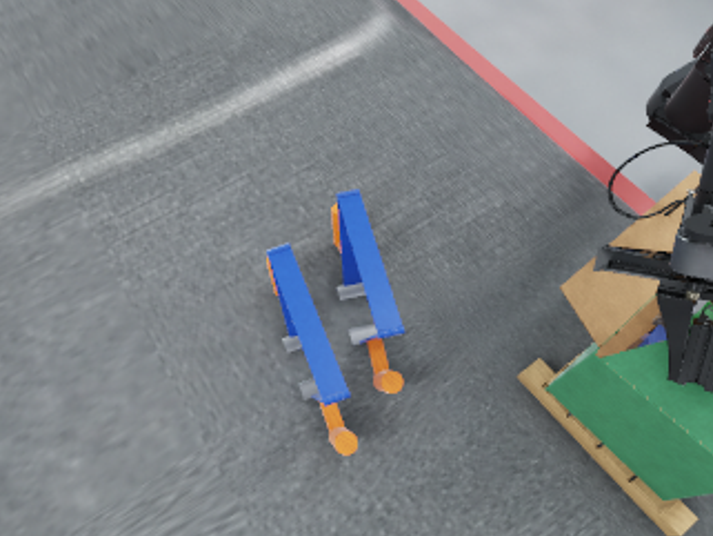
* **the blue bracket at (347,212) z distance from camera:** 21 inches.
* **depth at the spot at (369,268):** 20 inches.
* **shallower of the spot at (591,130) and the spot at (345,207):** The spot at (345,207).
* **camera range to the spot at (620,419):** 20 inches.
* **distance camera to the spot at (623,241):** 20 inches.
* **the blue bracket at (347,212) / the spot at (640,417) distance:** 13 inches.
